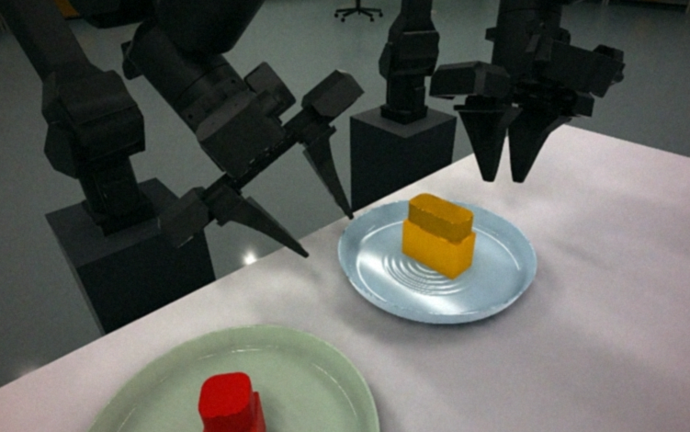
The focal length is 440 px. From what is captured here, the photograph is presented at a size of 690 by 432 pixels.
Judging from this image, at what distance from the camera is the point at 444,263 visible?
405 millimetres

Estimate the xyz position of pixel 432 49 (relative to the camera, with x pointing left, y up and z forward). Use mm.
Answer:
(-140, 267, 709)

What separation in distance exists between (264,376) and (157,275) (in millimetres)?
266

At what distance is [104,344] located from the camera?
14.33 inches

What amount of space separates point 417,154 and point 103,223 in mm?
501

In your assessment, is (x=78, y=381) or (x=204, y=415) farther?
(x=78, y=381)

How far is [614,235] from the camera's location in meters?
0.47

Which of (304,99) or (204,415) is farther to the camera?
(304,99)

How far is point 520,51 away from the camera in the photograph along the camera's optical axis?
0.40m

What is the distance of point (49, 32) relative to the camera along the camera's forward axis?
431mm

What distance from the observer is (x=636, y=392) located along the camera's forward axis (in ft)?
1.02

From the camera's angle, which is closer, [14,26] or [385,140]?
[14,26]

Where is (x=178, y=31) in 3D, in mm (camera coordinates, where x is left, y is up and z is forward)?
(109, 120, 291)

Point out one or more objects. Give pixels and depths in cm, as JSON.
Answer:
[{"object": "yellow block", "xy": [452, 236], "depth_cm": 38.7}, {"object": "blue plate", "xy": [373, 255], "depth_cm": 44.3}]

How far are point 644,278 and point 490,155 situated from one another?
7.16 inches

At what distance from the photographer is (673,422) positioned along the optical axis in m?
0.29

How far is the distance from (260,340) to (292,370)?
0.04 meters

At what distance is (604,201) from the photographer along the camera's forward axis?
0.53 meters
